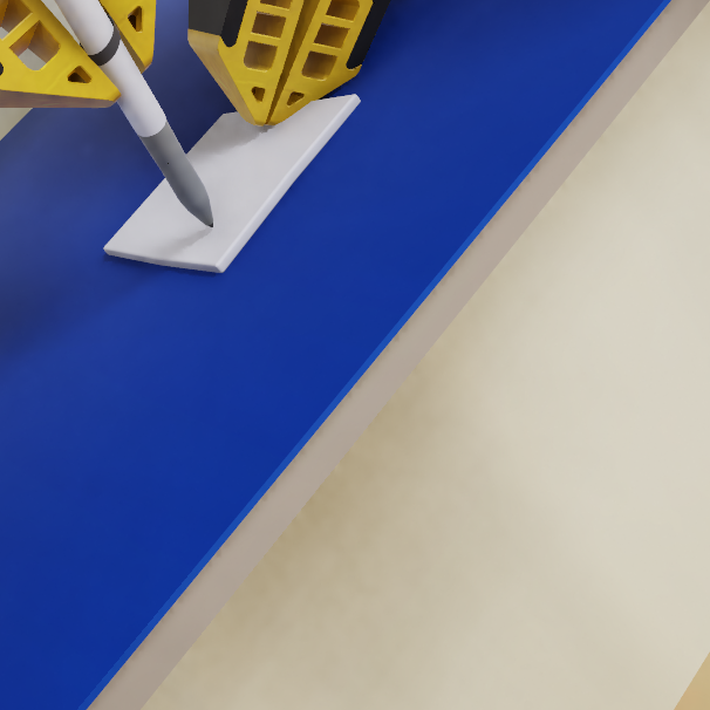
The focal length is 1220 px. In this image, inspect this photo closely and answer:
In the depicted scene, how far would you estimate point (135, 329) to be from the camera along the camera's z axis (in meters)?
0.394

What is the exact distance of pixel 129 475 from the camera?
1.094ft

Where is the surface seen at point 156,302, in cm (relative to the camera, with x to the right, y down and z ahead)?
(-6.6, -1.7, 39.9)

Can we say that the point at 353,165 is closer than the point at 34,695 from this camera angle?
No

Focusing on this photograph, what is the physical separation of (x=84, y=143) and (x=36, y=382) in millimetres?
190

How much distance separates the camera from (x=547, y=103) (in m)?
0.342

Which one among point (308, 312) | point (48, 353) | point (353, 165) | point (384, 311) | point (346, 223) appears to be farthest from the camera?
point (48, 353)

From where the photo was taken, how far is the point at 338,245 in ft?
1.165

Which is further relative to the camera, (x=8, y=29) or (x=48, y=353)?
(x=48, y=353)

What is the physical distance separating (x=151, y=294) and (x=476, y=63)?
0.130 meters

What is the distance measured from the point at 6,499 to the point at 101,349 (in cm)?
6.1

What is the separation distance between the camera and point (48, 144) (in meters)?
0.598

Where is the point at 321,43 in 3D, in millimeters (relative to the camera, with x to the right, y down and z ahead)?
(-12, -113, 437)

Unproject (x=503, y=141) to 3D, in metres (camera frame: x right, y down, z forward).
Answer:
(0.041, -0.060, 0.342)

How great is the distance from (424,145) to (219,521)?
0.137 m

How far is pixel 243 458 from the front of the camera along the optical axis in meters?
0.307

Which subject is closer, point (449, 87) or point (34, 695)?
point (34, 695)

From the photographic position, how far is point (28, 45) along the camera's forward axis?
344 millimetres

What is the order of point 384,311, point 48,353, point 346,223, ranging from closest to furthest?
point 384,311
point 346,223
point 48,353

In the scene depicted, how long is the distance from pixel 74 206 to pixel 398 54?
166 millimetres

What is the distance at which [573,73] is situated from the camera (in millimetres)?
345

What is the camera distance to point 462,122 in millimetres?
363

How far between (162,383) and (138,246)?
87 mm
